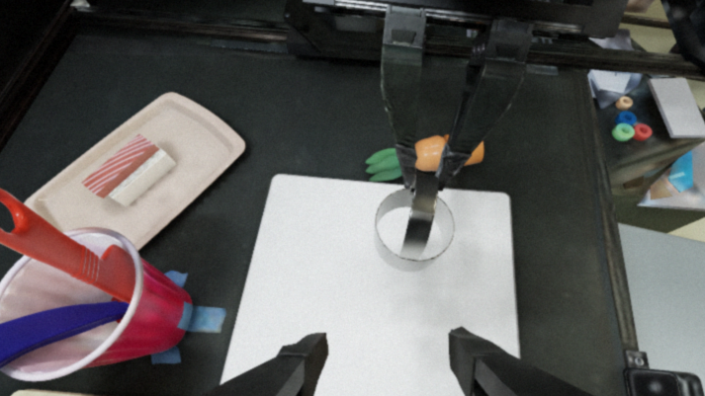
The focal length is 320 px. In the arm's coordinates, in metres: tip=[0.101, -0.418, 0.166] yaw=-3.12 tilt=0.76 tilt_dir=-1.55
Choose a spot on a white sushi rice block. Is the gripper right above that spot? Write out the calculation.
White sushi rice block: pixel (160, 159)
Where the gripper would land: (378, 347)
Error right in the picture ≈ -0.246 m
Error up in the picture ≈ 0.198 m
Picture right, in the arm's axes = (cos(yaw), sin(yaw)) = (cos(-3.12), sin(-3.12)) = (-1.000, -0.022)
Picture up, in the arm's axes = (-sin(yaw), cos(yaw)) = (0.022, -1.000)
Move = error right × picture right + error up × picture up = -0.246 × (-1.000, -0.022) + 0.198 × (0.022, -1.000) = (0.250, -0.193) m
New position = tip + move = (0.101, -0.418) + (0.250, -0.193) = (0.351, -0.611) m
Length of the move = √(0.250² + (-0.193)²) = 0.316 m
Lined up (within 0.02 m)? 0.316 ≥ 0.02, so no
